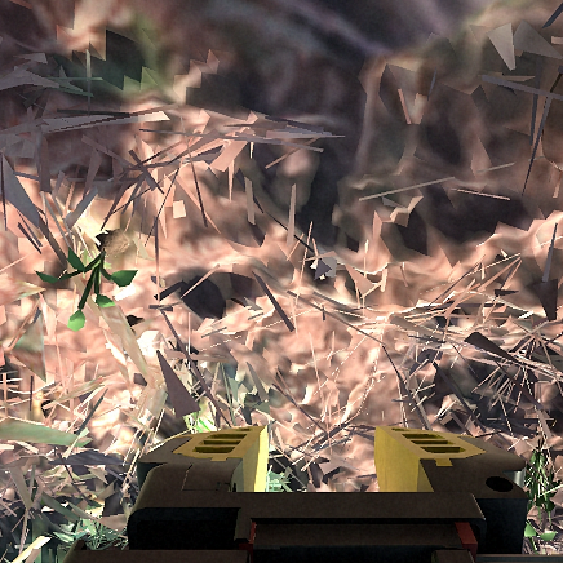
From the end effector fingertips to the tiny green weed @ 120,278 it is 90 millimetres.
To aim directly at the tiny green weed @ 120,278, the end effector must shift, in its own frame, up.
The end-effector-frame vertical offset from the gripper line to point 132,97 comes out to 114 millimetres up.
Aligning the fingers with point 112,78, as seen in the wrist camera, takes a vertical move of 120 millimetres up.
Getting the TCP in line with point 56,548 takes 155 millimetres to the left and 137 millimetres down.
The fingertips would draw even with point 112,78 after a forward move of 5 millimetres.
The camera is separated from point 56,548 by 349 millimetres.
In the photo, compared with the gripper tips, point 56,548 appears lower.
